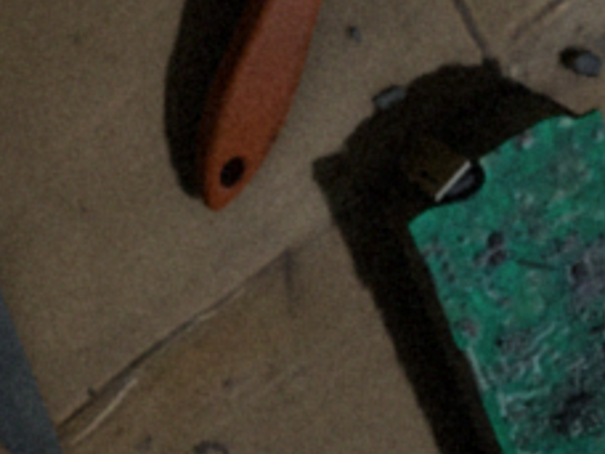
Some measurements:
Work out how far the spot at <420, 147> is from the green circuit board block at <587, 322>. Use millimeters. 86 millimeters or so.
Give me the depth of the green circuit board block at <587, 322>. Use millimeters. It's 308 millimeters away.
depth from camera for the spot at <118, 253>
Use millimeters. 265 millimeters.
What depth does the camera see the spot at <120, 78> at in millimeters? Close to 241 millimeters.
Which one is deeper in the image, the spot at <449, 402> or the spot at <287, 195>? I think the spot at <449, 402>.
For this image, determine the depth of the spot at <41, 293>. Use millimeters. Its depth is about 261 millimeters.
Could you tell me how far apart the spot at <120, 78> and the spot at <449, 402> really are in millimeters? Roughly 184 millimeters.
